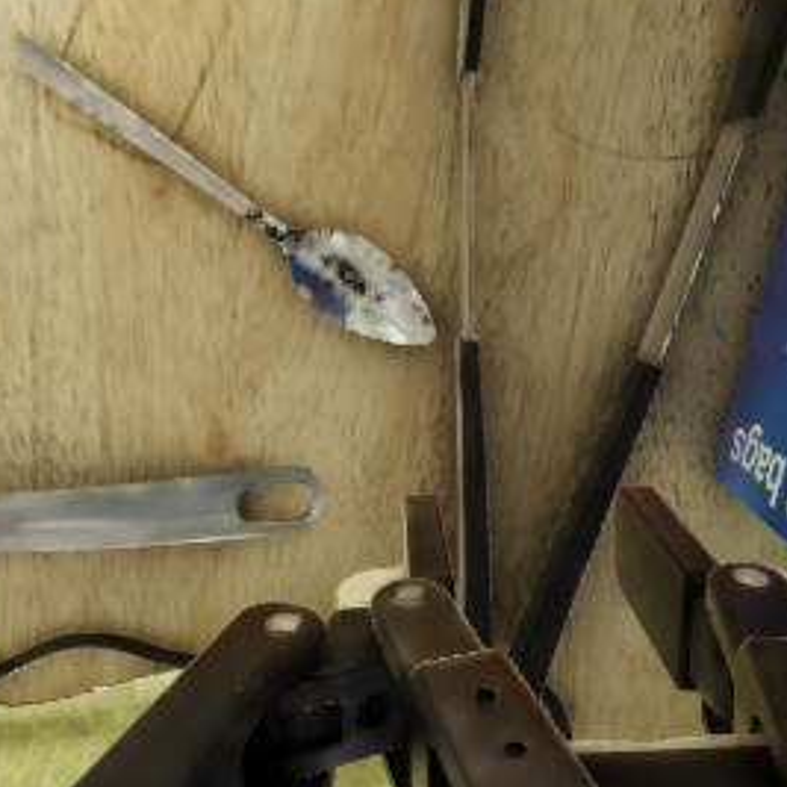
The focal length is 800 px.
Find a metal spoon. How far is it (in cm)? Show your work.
Pixel: (349, 281)
Edge pixels: (11, 56), (436, 338)
Span in pixels = √((436 − 11)² + (338 − 56)²) = 510 px
Physical span ≈ 15.1 cm
Distance from the camera = focal length × physical span ÷ span in pixels = 800 × 15.1 ÷ 510 = 23.7 cm
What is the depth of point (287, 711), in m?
0.108
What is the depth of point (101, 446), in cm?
26.5
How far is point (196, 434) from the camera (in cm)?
26.4
